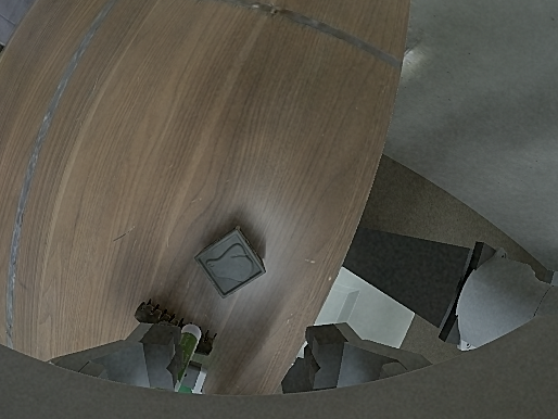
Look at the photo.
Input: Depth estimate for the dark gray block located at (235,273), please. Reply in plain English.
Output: The camera is separated from the dark gray block located at (235,273) by 26.1 centimetres.
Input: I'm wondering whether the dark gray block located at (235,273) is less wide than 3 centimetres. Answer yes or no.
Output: no
